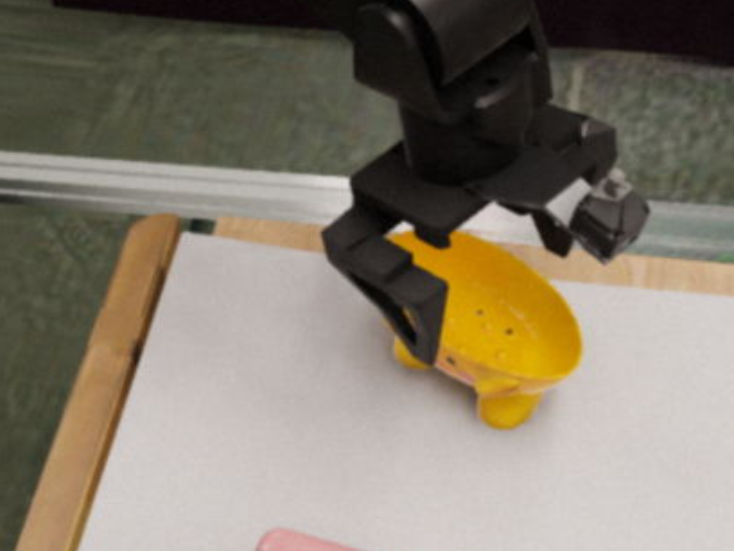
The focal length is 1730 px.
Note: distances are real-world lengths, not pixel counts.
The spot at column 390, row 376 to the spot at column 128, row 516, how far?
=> approximately 16.1 cm
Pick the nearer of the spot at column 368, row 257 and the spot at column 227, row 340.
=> the spot at column 368, row 257
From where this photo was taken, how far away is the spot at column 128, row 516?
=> approximately 89.3 cm
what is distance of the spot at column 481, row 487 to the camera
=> approximately 89.3 cm
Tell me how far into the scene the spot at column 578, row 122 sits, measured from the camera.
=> approximately 83.2 cm
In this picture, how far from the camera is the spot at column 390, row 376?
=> approximately 94.5 cm
